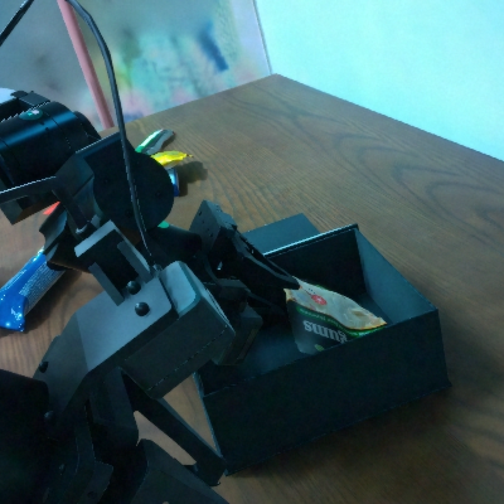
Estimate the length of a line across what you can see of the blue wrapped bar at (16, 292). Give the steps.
Actual span ≈ 4.4 cm
Edges: (7, 282), (32, 308)
Span in pixels = sqrt((32 - 7)^2 + (308 - 282)^2) = 36 px
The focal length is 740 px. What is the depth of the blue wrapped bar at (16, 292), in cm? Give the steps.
Depth = focal length * actual span / span in pixels = 740 * 4.4 / 36 = 90.4 cm
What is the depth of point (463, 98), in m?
1.156
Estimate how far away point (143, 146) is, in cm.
134.3
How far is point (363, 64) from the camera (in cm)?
142.9
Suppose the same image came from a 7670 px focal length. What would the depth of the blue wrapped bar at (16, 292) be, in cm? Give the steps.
Depth = focal length * actual span / span in pixels = 7670 * 4.4 / 36 = 937.4 cm
